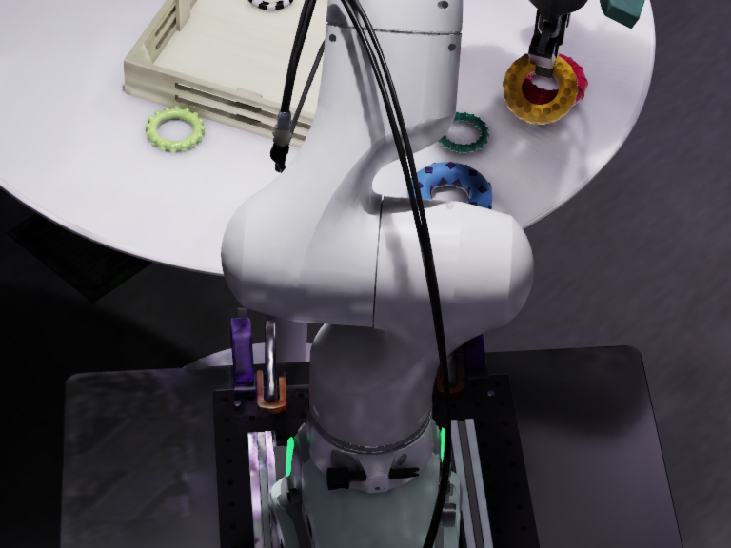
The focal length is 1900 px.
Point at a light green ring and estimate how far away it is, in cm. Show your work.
Position in the image: (178, 111)
Endpoints: (145, 132), (204, 126)
Size in the image = √((204 − 145)² + (132 − 126)²) = 59 px
True size ≈ 6.6 cm
Distance = focal length × true size / size in the image = 1900 × 6.6 / 59 = 212.5 cm
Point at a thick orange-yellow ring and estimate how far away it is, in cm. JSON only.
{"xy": [551, 111], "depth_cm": 221.2}
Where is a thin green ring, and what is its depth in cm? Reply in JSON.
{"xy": [480, 125], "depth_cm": 221.8}
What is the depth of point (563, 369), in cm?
199.8
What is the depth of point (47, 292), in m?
3.368
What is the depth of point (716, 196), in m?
3.671
